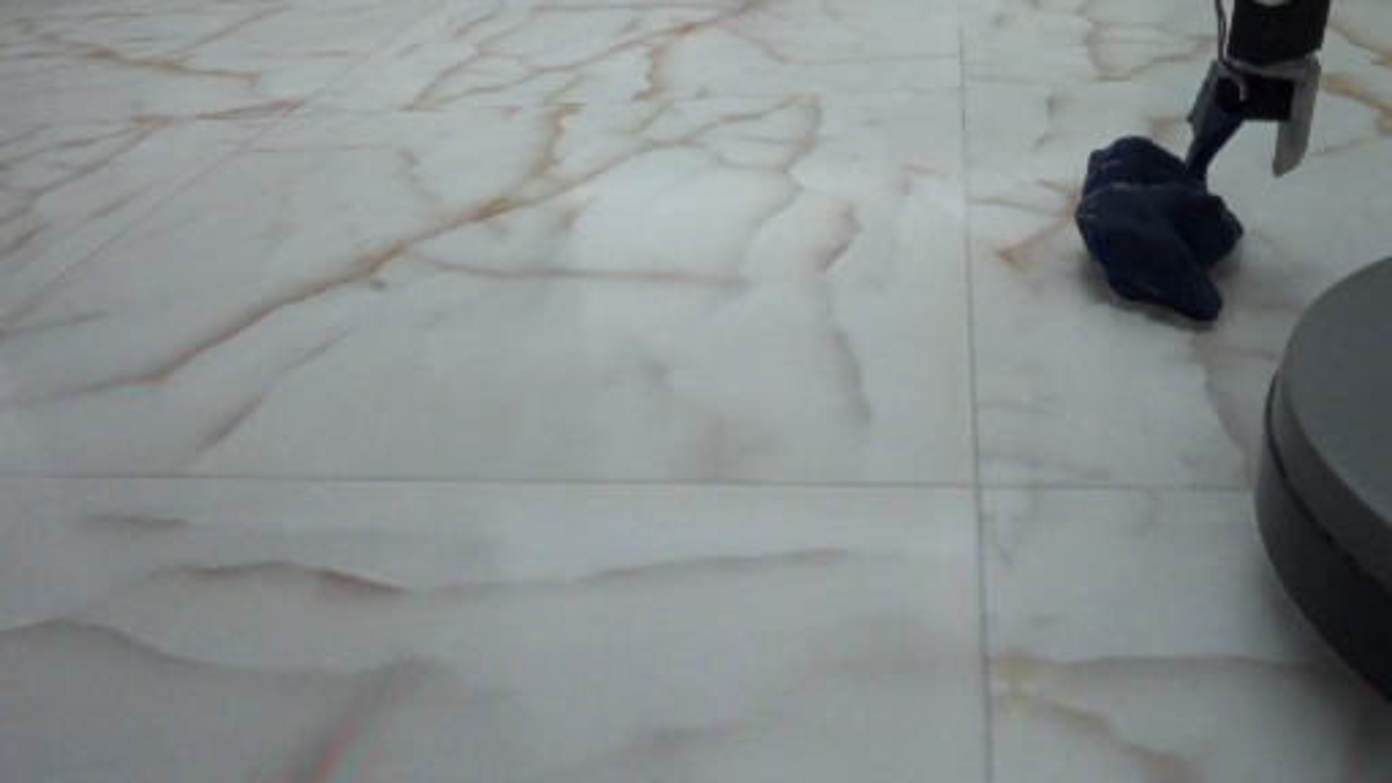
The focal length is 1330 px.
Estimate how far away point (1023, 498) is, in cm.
56.4
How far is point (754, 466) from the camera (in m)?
0.606
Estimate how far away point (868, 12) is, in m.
1.349
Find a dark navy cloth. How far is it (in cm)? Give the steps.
Pixel: (1154, 202)
Endpoints: (1079, 203), (1233, 247)
Size in the image = √((1233 − 1079)² + (247 − 203)²) = 160 px
True size ≈ 8.6 cm
Distance from the camera = focal length × true size ÷ size in the image = 1330 × 8.6 ÷ 160 = 71.5 cm
